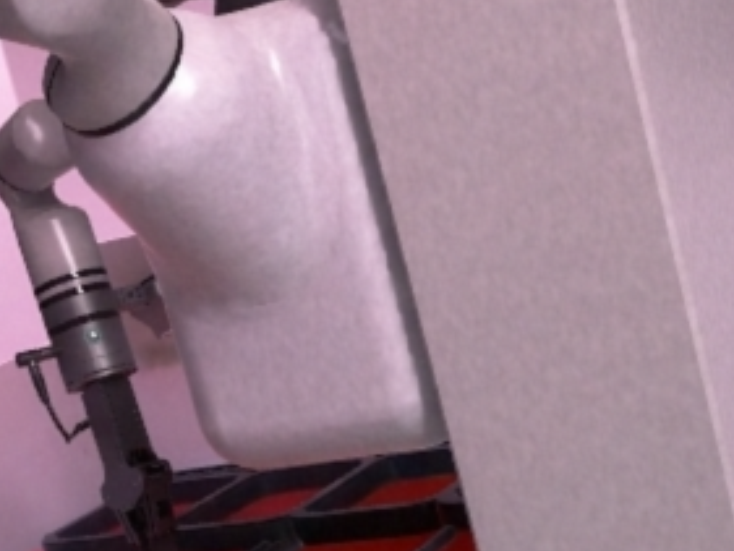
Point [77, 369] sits 1.317 m from the camera.
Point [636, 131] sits 0.896 m from the camera.
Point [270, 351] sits 1.029 m from the camera.
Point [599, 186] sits 0.910 m from the camera.
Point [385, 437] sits 1.017 m from the camera.
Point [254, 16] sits 1.002 m from the camera.
